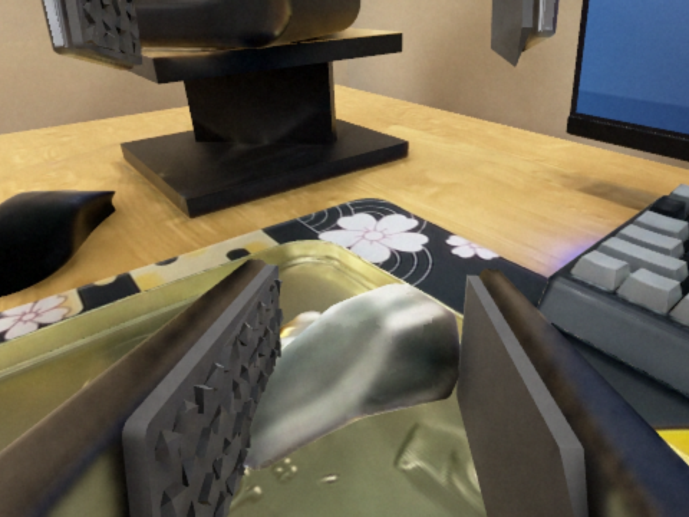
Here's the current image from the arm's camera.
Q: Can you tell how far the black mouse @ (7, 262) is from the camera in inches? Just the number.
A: 11.5
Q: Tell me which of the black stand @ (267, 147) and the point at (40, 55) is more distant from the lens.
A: point at (40, 55)
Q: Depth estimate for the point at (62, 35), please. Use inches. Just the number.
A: 3.7
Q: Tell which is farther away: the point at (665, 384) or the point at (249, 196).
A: point at (249, 196)
